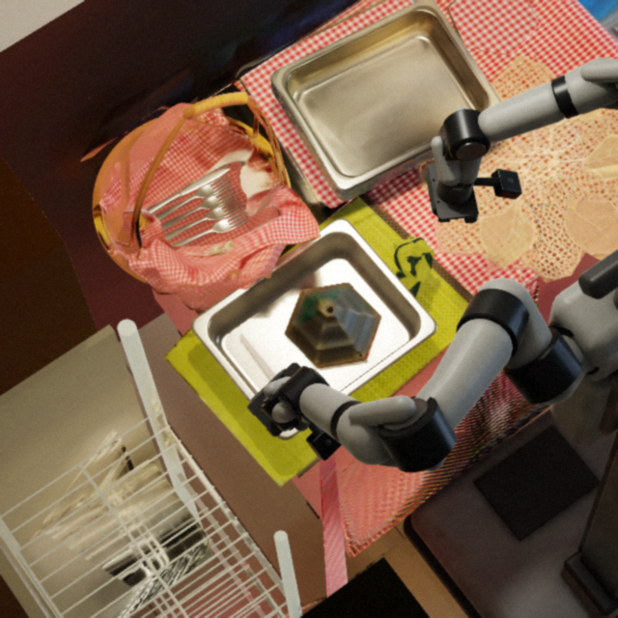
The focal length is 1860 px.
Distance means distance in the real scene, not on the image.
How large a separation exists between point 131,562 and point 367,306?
58.2 centimetres

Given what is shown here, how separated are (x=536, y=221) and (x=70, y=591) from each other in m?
1.005

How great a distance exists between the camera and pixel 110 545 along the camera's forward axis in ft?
10.236

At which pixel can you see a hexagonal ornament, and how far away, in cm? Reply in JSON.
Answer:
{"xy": [338, 321], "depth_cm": 305.4}

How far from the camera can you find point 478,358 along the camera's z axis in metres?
2.454

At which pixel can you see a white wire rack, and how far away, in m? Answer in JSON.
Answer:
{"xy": [140, 528], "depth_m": 3.129}

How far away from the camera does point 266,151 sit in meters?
3.149

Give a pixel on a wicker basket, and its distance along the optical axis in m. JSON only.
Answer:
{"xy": [113, 180], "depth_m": 3.168}

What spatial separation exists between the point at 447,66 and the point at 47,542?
1.076 m

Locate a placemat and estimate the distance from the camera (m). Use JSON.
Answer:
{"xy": [374, 204], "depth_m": 3.198}

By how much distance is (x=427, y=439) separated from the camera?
7.779 feet

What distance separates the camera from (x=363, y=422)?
2.432m

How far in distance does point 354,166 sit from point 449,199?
1.003 feet

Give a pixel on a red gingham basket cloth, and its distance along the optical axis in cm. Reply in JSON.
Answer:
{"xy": [262, 249], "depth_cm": 303.9}

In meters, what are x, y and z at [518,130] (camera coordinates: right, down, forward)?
(0.314, -0.267, 2.785)

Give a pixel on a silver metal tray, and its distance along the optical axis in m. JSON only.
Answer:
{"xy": [214, 328], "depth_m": 3.083}

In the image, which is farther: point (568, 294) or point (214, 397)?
point (214, 397)

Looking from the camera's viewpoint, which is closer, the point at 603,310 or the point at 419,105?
the point at 603,310

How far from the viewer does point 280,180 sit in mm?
3103

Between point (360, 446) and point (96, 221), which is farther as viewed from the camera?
point (96, 221)

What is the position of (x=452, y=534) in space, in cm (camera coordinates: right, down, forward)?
(27.5, 43.3, 356.5)

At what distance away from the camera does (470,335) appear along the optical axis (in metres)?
2.478

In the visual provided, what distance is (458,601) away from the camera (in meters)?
3.624
